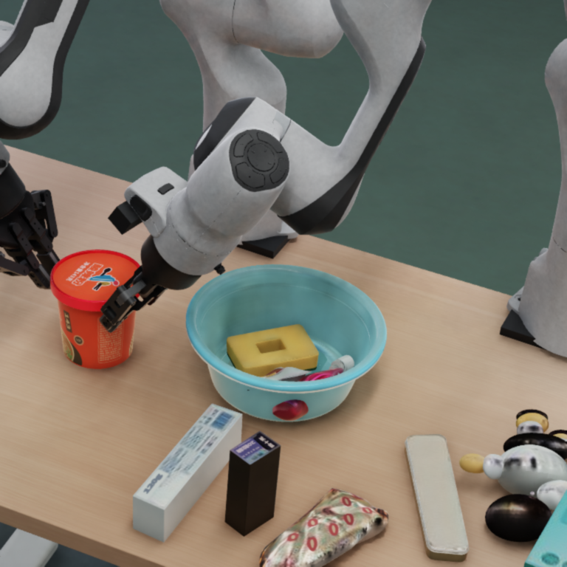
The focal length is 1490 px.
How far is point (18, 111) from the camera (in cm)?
159.8
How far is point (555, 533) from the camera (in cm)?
154.1
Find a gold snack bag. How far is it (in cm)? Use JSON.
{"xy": [335, 528], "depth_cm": 160.6}
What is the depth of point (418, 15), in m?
1.559
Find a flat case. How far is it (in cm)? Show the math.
Pixel: (443, 517)
Edges: (414, 503), (457, 494)
Size in pixels = √((457 - 414)² + (503 - 494)²) = 44 px
True size ≈ 4.9 cm
Depth = focal length · true size / size in pixels = 1490 · 4.9 / 44 = 165.9 cm
